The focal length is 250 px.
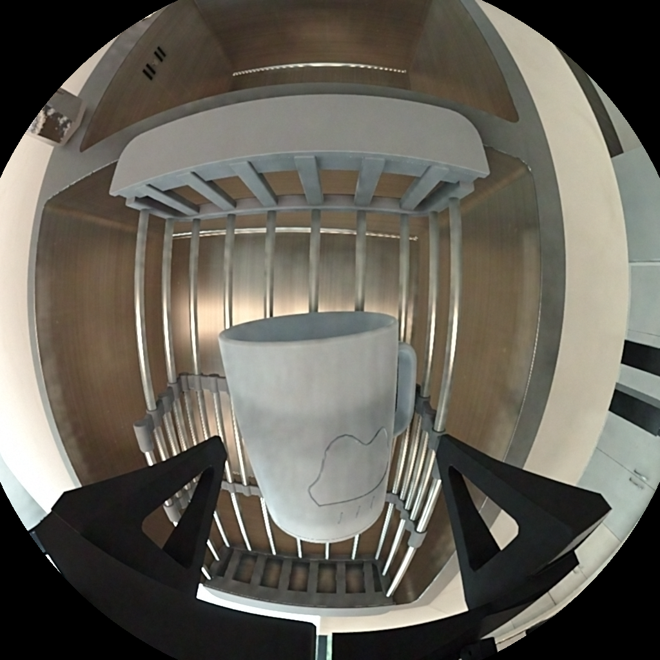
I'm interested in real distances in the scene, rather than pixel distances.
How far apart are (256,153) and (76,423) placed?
0.288m

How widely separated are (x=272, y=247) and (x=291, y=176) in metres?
0.055

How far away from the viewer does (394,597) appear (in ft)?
0.487

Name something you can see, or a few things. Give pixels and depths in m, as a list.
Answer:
- white cup (319, 447): 0.084 m
- metal dish rack (372, 133): 0.081 m

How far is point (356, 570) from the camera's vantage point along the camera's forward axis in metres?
0.191

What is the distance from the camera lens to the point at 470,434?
0.151 m

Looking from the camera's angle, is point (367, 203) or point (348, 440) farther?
point (367, 203)

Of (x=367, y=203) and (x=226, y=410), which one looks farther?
(x=226, y=410)

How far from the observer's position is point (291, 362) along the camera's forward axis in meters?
0.077

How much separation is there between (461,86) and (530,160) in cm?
13.1

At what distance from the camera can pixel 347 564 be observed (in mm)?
201

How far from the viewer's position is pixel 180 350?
322 mm

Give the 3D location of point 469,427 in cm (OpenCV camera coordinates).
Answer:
(10.2, 7.1, 15.4)

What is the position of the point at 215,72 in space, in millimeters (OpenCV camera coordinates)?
(-178, -400, 209)

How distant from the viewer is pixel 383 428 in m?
0.096

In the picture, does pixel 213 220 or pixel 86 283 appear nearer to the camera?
pixel 86 283

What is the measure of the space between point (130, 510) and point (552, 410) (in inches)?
7.87

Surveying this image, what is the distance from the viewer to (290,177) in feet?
0.502
